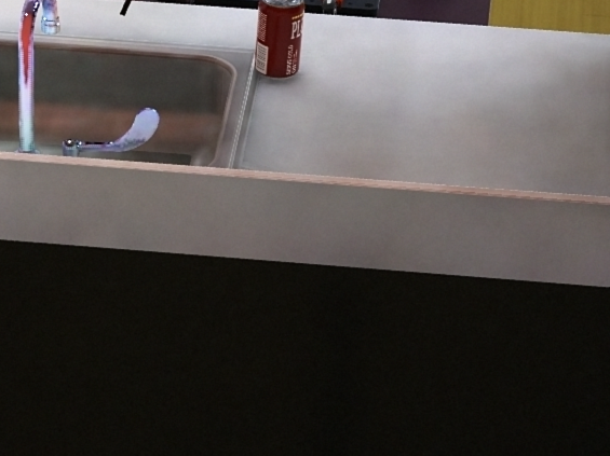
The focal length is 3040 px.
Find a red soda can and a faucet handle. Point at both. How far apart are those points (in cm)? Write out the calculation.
Red soda can: at (278, 60), depth ≈ 377.2 cm
Faucet handle: at (130, 141), depth ≈ 350.7 cm
Offset in the image plane ≈ 20.4 cm
Depth offset = 377.2 - 350.7 = 26.5 cm
Distance = √(offset in the image plane² + depth offset²) = √(20.4² + 26.5²) = 33.4 cm
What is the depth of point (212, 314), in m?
3.46
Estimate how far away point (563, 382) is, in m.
3.45
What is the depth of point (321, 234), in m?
3.39
